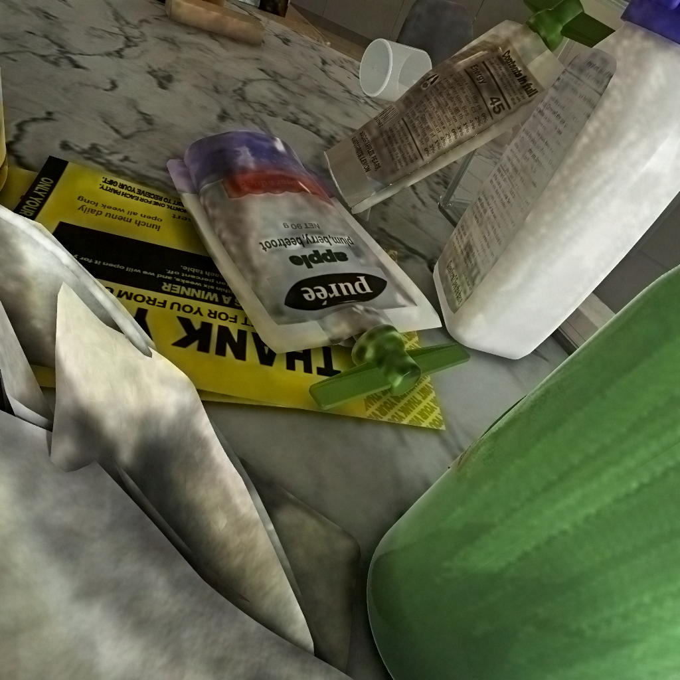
The depth of the food pouch at (x=493, y=80) is 21.3 centimetres.
The brown block at (x=211, y=20) has a depth from the camera of 39.5 centimetres.
For the point at (x=450, y=317) versus the bottle at (x=577, y=188), the deeper object is the point at (x=450, y=317).
From the viewpoint, the point at (x=663, y=143) is farther than the point at (x=226, y=609) by approximately 7.3 centimetres.
A straight line from the food pouch at (x=493, y=80) to the brown block at (x=211, y=20) would be 28.9 centimetres long.
The camera sees the point at (x=659, y=34) at a depth of 14.2 centimetres.
In the real scene, the packet at (x=317, y=296) and the bottle at (x=577, y=188) are separated by 9.1 centimetres, point to point.
Of the point at (x=670, y=116) and the point at (x=195, y=177), nearest the camera position is the point at (x=670, y=116).
